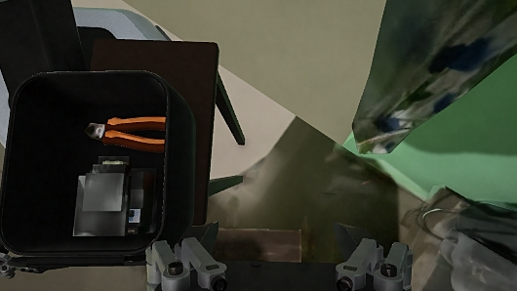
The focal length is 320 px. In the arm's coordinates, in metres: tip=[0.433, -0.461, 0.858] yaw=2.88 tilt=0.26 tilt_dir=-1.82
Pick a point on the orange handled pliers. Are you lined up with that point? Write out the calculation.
Orange handled pliers: pixel (138, 143)
Where the gripper would land: (272, 210)
Error right in the picture ~ -0.177 m
Error up in the picture ~ 0.093 m
Picture right, in the arm's axes = (cos(yaw), sin(yaw)) = (cos(2.88), sin(2.88)) = (-0.966, 0.259)
Picture up, in the arm's axes = (-sin(yaw), cos(yaw)) = (-0.259, -0.966)
Move = error right * picture right + error up * picture up = -0.177 * (-0.966, 0.259) + 0.093 * (-0.259, -0.966) = (0.147, -0.136) m
Goal = tip + move = (0.433, -0.461) + (0.147, -0.136) = (0.580, -0.597) m
Length of the move = sqrt(0.147**2 + (-0.136)**2) = 0.200 m
Lined up (within 0.02 m)? 0.200 >= 0.02, so no
